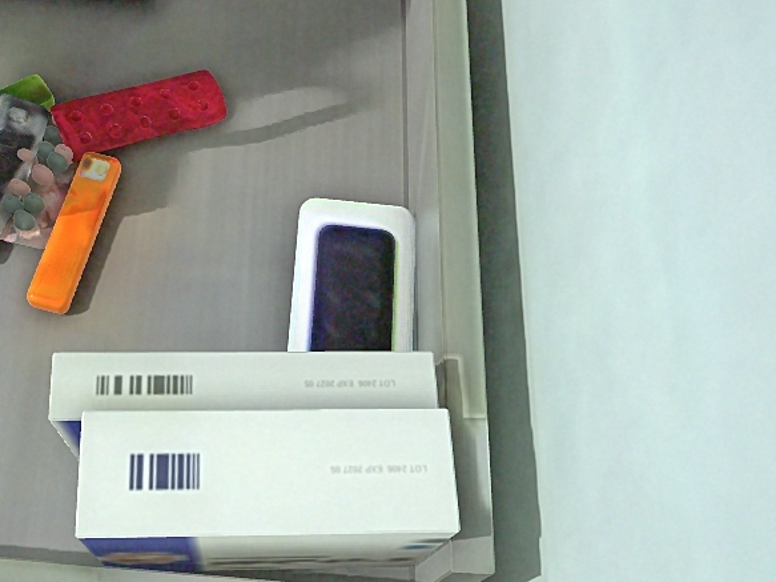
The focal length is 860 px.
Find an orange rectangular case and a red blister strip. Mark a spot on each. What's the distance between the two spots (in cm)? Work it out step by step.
Orange rectangular case: at (69, 248), depth ≈ 38.3 cm
Red blister strip: at (191, 91), depth ≈ 42.2 cm
Gap across the image ≈ 9.8 cm
Depth gap = 42.2 - 38.3 = 3.9 cm
Straight-line distance = √(gap across the image² + depth gap²) = √(9.8² + 3.9²) = 10.5 cm
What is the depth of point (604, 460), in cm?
26.5
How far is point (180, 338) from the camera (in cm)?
38.3
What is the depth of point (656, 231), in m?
0.239
